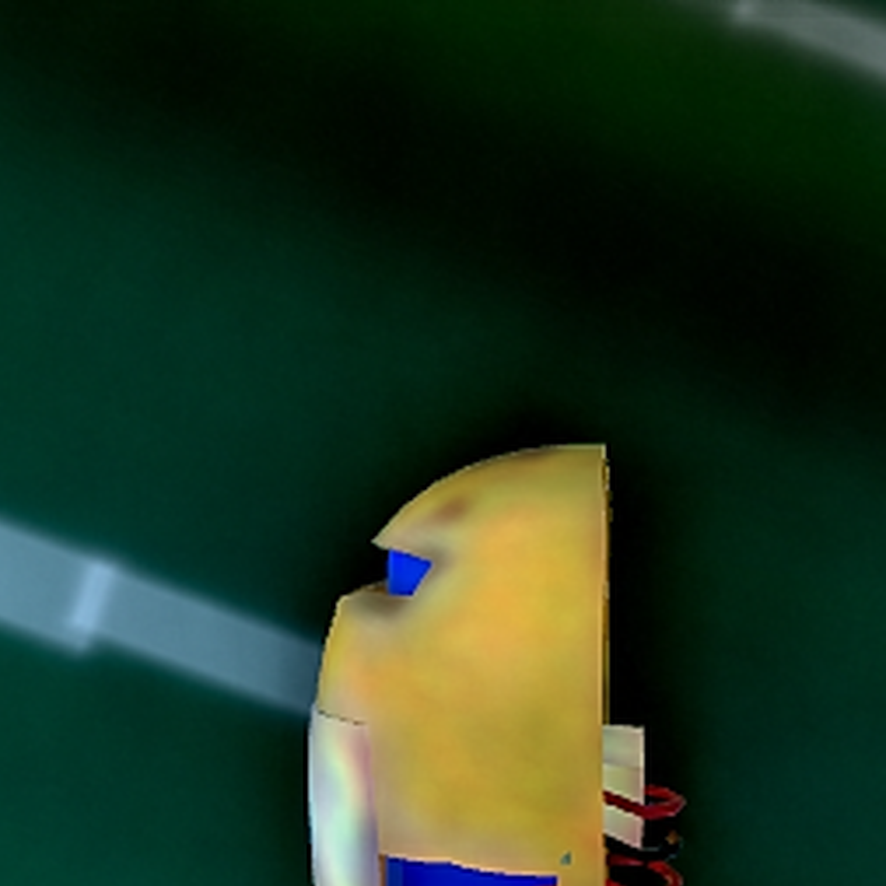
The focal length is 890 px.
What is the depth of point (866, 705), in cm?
12.4
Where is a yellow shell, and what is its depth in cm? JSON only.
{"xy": [492, 635], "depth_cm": 9.4}
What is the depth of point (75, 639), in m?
0.12
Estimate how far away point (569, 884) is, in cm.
9.6
